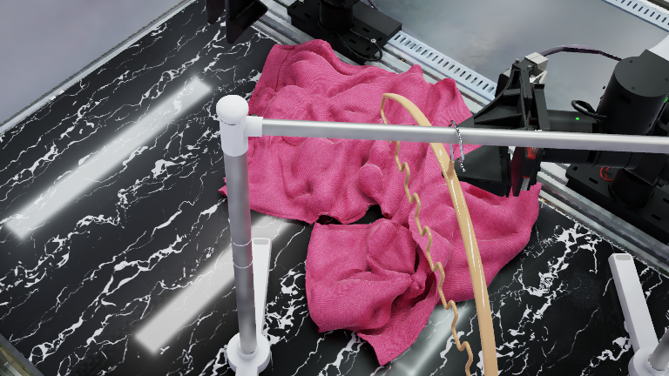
> How far into the scene is the spot at pixel (x=658, y=352), counting from the camera? A rough figure will do. Tell me briefly.
Around 1.0 m.
> Range to the orange hanger seen at (x=478, y=271)? A rough figure will do. Answer in a sentence.
I'd say 0.7 m.
> Give me the depth of the spot at pixel (x=173, y=78). A rough figure will do. Answer in a sentence.
I'd say 1.4 m.
> In this picture, how far from the camera is the spot at pixel (x=138, y=2)? A rough figure will do. Answer in a sentence.
I'd estimate 1.5 m.
